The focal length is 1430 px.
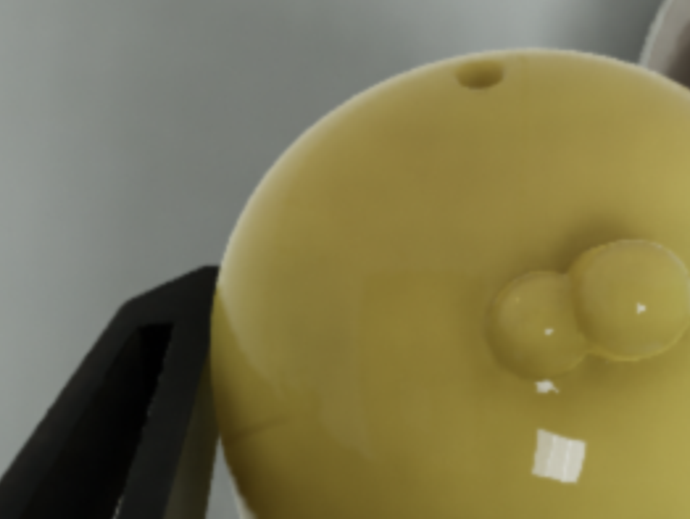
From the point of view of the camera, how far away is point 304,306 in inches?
3.80

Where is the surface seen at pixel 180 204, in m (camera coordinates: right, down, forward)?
(-0.035, -0.012, 0.306)

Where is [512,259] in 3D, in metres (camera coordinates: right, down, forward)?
(0.011, 0.000, 0.092)

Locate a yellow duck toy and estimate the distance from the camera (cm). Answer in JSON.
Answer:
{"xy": [433, 409], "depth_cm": 9.1}

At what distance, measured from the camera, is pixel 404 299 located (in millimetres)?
93

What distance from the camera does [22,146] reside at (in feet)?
1.019

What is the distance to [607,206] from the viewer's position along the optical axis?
0.093 meters

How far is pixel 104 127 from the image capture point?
31.0 cm

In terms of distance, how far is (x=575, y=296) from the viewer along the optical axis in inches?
3.39

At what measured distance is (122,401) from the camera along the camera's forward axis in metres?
0.111

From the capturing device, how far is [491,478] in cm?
9.0
